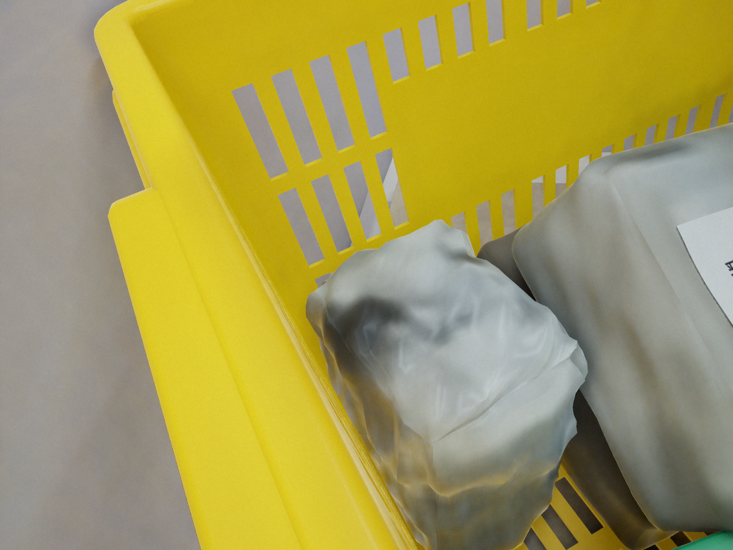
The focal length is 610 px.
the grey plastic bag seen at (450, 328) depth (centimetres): 21.6
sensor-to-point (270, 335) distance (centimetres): 9.3
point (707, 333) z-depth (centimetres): 18.4
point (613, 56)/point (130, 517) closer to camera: point (130, 517)
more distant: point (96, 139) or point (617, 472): point (617, 472)
